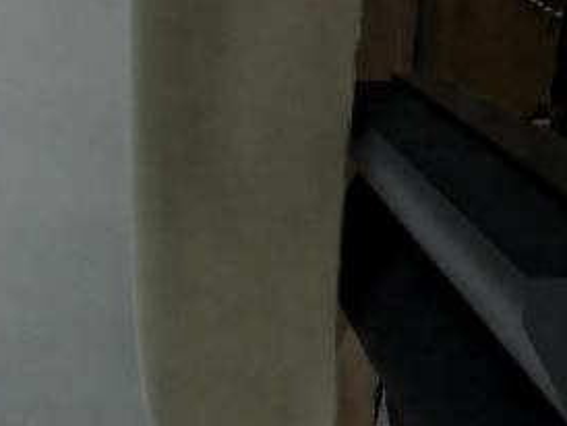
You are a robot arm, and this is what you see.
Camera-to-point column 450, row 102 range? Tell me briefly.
Roughly 9.6 cm from the viewpoint.
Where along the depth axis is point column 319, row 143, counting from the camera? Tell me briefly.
Depth: 9.3 cm.
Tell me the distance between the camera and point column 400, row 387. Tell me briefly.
Somewhere near 8.2 cm.
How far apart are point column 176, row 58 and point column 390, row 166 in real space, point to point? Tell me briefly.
Approximately 2.8 cm.
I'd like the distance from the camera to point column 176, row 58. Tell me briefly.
Around 9.9 cm.
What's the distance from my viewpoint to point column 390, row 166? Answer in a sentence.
The depth is 8.4 cm.
